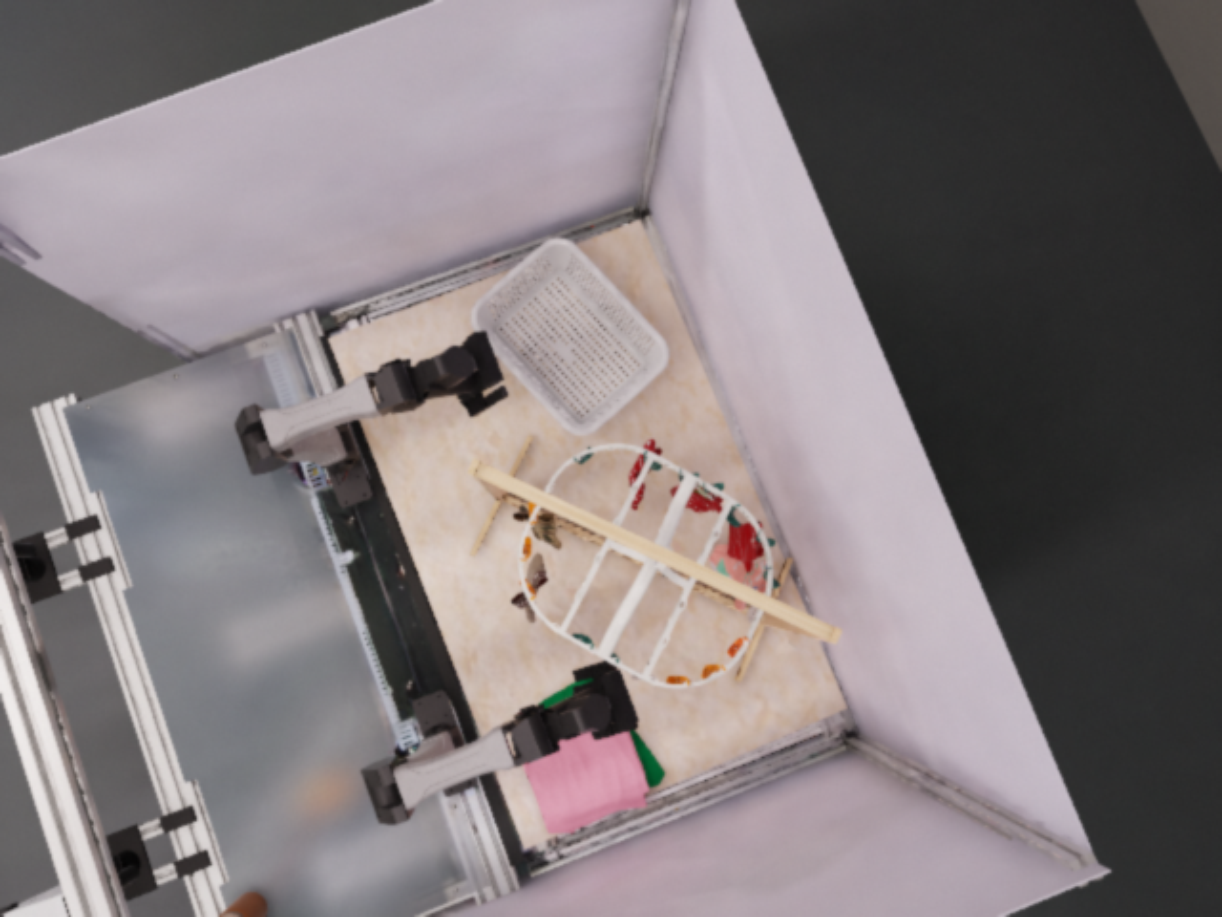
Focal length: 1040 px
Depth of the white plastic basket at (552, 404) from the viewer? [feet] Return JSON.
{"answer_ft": 6.8}
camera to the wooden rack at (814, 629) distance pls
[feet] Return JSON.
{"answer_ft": 5.0}
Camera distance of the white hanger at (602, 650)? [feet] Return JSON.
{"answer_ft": 5.3}
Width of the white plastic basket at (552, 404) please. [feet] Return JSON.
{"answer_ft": 1.2}
